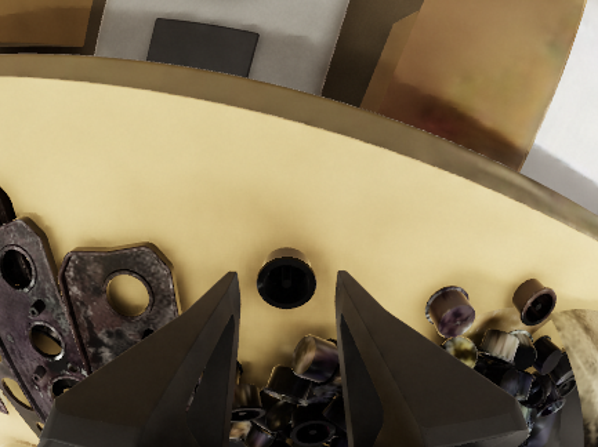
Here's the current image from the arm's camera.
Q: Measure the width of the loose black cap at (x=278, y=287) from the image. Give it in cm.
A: 2.0 cm
